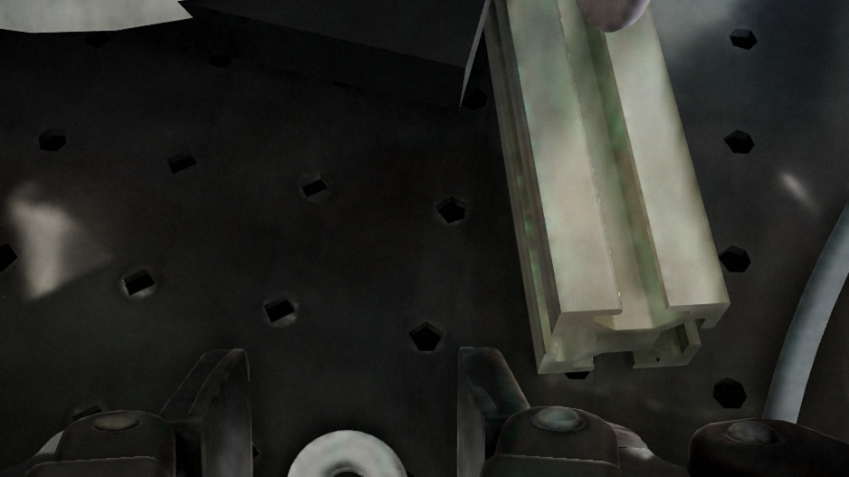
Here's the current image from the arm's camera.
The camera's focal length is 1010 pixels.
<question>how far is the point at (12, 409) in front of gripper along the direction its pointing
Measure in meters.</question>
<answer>0.014 m.</answer>
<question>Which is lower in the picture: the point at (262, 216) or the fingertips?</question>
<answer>The fingertips.</answer>
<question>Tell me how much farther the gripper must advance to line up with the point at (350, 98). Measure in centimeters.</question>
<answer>5.0 cm.</answer>
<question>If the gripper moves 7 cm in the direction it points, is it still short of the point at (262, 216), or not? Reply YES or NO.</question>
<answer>NO.</answer>
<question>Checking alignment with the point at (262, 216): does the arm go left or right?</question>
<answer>Left.</answer>
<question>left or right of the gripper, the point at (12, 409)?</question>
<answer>Left.</answer>
